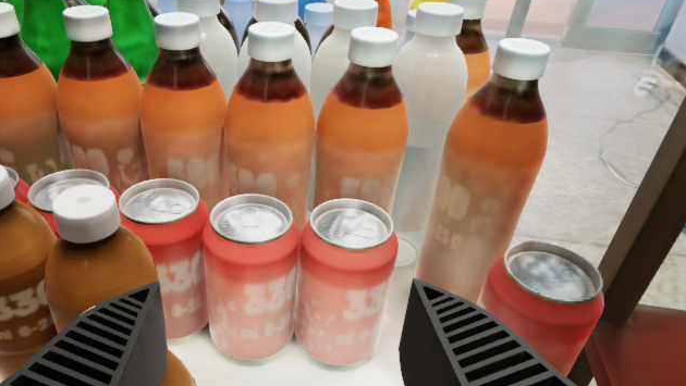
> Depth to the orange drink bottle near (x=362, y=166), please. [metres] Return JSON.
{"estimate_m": 0.364}
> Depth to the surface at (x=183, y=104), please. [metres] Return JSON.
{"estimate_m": 0.353}
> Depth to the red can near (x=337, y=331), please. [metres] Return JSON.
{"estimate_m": 0.358}
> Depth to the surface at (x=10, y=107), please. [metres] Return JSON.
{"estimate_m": 0.353}
